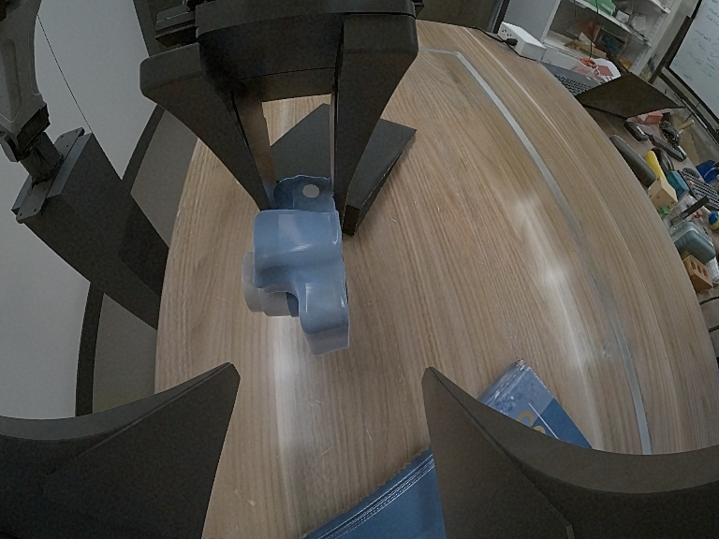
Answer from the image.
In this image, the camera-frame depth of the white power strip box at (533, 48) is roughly 0.57 m.
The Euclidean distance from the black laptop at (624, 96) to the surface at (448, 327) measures 0.83 m.
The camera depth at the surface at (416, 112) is 0.41 m.
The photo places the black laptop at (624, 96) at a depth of 0.54 m.
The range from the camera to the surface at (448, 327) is 0.27 m.
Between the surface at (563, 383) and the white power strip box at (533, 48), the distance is 0.76 m.
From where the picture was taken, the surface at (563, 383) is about 0.25 m away.
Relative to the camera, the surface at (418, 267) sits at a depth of 0.29 m.
